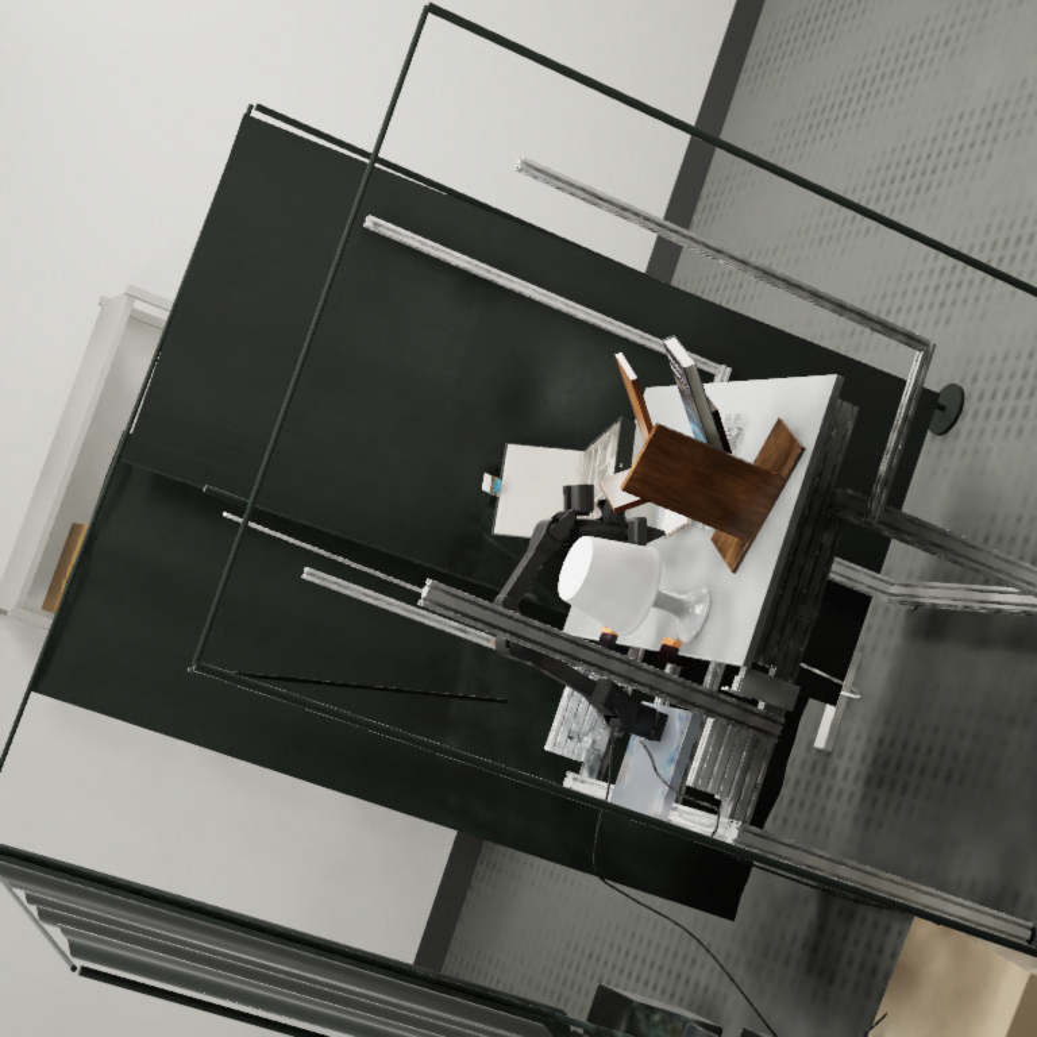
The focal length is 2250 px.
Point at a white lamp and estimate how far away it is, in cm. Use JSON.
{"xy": [588, 578], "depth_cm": 446.8}
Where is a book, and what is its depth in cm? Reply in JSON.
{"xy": [700, 420], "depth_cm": 439.6}
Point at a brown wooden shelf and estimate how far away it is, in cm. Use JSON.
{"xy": [689, 489], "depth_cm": 443.0}
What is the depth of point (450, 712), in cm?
539.5
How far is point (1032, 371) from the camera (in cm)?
543.5
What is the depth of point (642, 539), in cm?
473.4
